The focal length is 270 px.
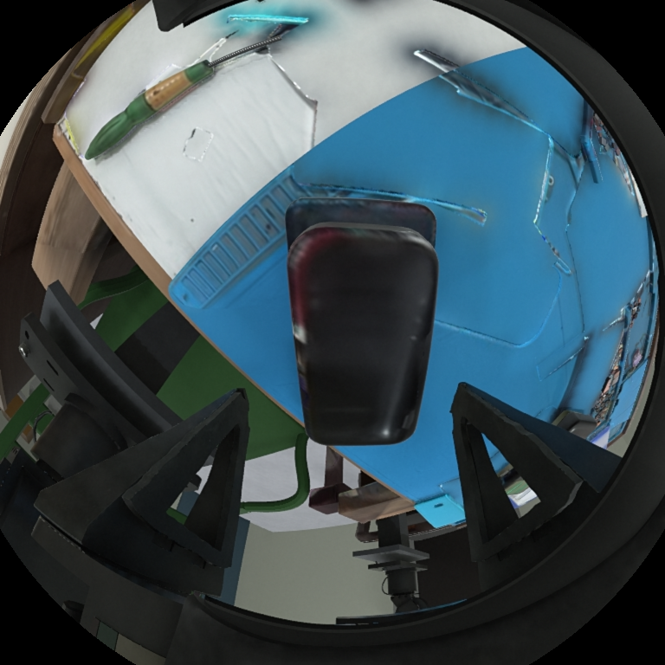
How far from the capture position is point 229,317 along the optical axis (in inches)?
5.63

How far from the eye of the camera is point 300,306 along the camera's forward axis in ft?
0.318

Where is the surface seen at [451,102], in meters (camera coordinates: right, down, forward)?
(0.054, -0.104, 0.080)

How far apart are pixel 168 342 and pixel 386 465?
0.813ft

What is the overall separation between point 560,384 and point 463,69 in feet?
0.768

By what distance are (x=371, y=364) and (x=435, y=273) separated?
45mm

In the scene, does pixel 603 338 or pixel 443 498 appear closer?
pixel 603 338

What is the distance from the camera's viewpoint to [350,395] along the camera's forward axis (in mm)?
119

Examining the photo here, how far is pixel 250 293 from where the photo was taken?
0.135 m

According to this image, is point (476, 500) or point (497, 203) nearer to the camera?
point (476, 500)

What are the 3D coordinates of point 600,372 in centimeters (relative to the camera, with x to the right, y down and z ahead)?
(25.4, 3.8, 15.9)

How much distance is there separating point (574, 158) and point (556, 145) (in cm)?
1.6

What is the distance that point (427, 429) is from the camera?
189mm

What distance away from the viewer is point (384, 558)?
1.394 feet

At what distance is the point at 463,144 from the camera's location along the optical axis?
0.296 ft

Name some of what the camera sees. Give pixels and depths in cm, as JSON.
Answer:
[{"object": "cyan phone back cover", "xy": [432, 511], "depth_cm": 27.5}, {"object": "black phone", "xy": [360, 324], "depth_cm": 10.0}]

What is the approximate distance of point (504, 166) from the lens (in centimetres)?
9.3

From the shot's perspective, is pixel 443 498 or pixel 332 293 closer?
pixel 332 293
